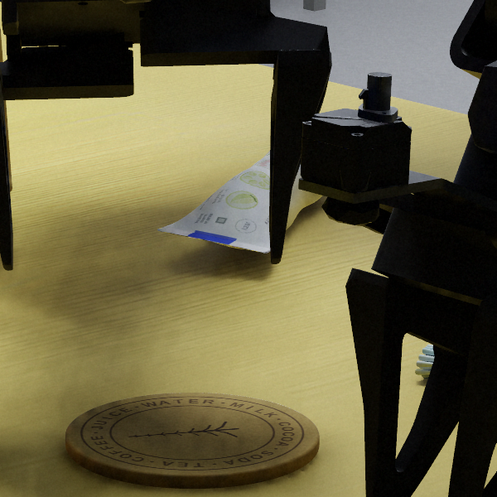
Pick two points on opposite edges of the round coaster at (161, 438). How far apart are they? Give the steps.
True size: about 9.6 cm
Edges: (65, 440), (319, 440)
Apparent size = 319 - 65 = 254 px
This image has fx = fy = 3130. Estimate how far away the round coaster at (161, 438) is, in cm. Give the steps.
Distance from the camera = focal length * true size / apparent size = 3130 * 9.6 / 254 = 118.3 cm
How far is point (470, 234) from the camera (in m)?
1.008
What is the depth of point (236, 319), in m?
1.355
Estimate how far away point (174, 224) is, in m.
1.436
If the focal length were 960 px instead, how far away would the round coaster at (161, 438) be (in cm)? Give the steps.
Distance from the camera = focal length * true size / apparent size = 960 * 9.6 / 254 = 36.3 cm
